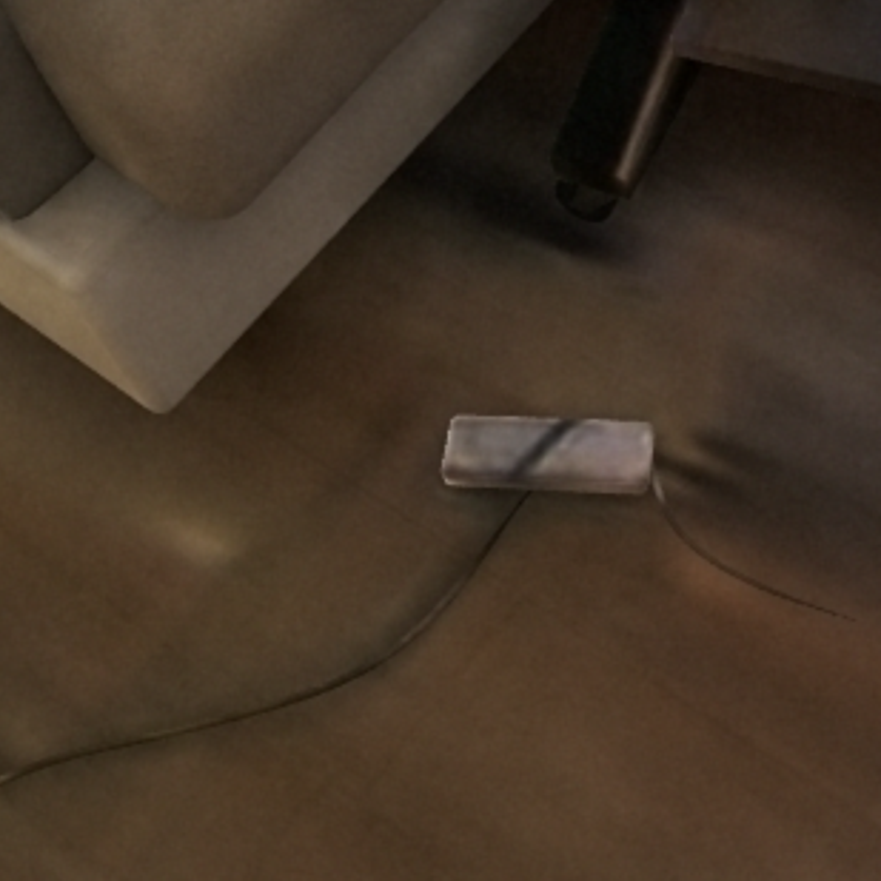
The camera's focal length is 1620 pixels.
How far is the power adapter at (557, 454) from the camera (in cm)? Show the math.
True size ≈ 16.0 cm
Edge pixels: (445, 451), (652, 458)
Size in pixels = √((652 − 445)² + (458 − 451)²) = 207 px
Distance from the camera = focal length × true size ÷ size in pixels = 1620 × 16.0 ÷ 207 = 125.2 cm
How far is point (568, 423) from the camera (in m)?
1.240
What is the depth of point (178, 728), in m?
1.183
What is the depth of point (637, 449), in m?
1.214
